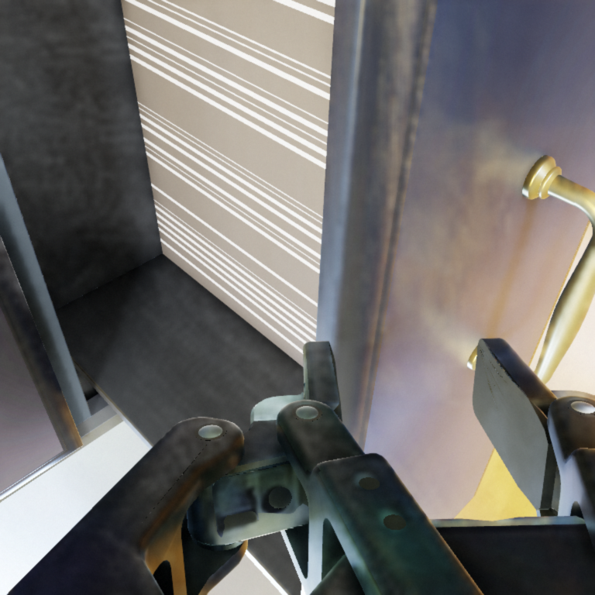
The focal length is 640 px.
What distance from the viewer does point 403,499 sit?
92mm

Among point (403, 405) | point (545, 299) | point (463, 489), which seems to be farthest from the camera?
point (463, 489)

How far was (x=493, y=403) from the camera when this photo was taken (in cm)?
15.6

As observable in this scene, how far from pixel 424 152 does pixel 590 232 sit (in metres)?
1.134

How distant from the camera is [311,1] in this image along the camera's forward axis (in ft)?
1.165

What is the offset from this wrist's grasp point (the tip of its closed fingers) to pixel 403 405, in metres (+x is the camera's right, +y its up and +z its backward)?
(0.015, -0.025, -0.086)

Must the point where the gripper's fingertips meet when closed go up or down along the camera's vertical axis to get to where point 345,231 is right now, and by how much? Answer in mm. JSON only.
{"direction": "up", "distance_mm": 36}

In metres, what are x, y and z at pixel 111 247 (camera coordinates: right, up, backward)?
(-0.182, 0.049, -0.623)

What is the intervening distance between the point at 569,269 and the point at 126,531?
30.0 cm

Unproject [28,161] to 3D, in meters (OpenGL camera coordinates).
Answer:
(-0.217, 0.110, -0.514)

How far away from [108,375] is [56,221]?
14.3 cm

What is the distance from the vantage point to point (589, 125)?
0.792 feet

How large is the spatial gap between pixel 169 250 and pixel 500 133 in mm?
510

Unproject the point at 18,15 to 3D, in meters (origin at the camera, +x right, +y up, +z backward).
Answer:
(-0.197, 0.200, -0.451)

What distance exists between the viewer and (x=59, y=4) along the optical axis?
0.467m

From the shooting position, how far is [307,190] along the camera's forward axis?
441 millimetres

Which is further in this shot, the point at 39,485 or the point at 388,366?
the point at 39,485

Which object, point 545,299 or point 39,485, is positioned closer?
point 545,299

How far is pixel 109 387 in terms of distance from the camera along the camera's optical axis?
548 mm

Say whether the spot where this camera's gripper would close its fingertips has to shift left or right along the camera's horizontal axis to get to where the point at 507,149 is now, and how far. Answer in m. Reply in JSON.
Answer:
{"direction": "right", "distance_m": 0.038}

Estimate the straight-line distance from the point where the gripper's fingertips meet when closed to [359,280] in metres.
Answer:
0.028

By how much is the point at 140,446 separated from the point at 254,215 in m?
1.126

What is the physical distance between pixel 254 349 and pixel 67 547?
0.496m

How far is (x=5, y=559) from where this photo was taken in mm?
1363

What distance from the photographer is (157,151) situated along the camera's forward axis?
57.5 centimetres

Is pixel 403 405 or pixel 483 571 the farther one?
pixel 403 405

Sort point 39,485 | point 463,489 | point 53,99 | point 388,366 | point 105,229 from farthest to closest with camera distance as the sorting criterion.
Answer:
point 39,485
point 105,229
point 53,99
point 463,489
point 388,366
